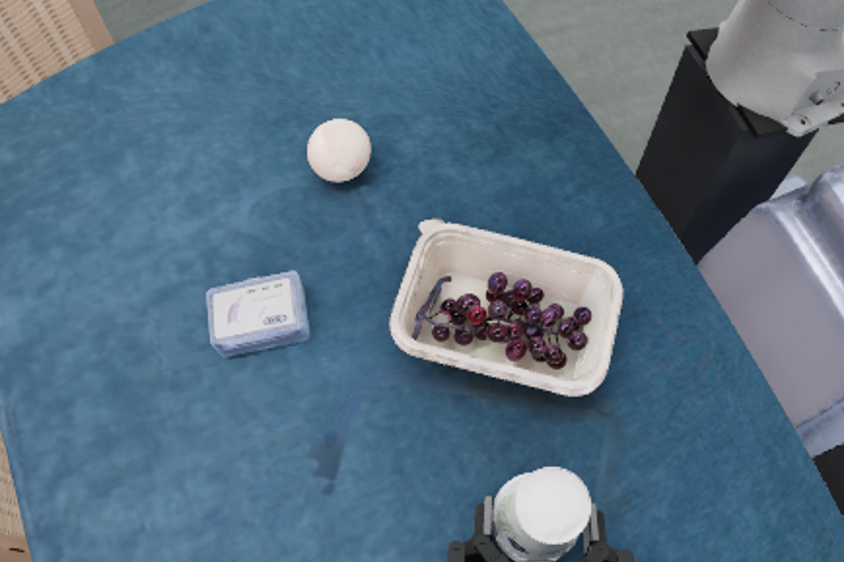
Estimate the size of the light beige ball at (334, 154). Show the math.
True size ≈ 6.0 cm
Edges: (316, 173), (361, 128)
Size in the image = √((361 − 316)² + (173 − 128)²) = 64 px
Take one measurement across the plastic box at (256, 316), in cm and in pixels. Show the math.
True size ≈ 6.4 cm
Edges: (249, 280), (264, 349)
Size in the image = √((264 − 249)² + (349 − 280)²) = 71 px
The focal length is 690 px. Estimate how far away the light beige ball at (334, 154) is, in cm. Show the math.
Distance from the camera = focal length × true size / size in the image = 690 × 6.0 / 64 = 64.7 cm
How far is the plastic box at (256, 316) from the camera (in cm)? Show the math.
Distance from the camera = focal length × true size / size in the image = 690 × 6.4 / 71 = 62.2 cm
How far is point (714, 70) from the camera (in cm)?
72.0
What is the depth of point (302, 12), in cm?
73.6
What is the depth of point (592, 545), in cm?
49.8
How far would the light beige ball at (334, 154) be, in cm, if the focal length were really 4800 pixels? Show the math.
Distance from the camera = focal length × true size / size in the image = 4800 × 6.0 / 64 = 450.0 cm
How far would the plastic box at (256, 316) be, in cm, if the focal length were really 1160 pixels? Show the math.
Distance from the camera = focal length × true size / size in the image = 1160 × 6.4 / 71 = 104.6 cm
